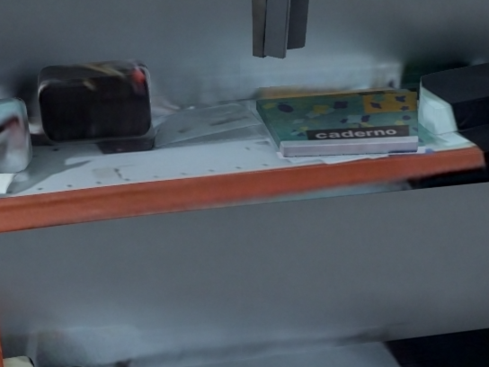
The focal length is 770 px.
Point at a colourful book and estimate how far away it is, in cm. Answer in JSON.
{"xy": [361, 121], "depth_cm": 106.1}
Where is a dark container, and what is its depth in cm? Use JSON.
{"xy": [89, 93], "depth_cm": 102.3}
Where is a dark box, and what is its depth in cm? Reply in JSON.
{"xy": [478, 89], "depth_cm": 110.2}
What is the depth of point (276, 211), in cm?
134.5
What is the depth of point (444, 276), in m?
1.484
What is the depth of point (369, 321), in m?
1.498
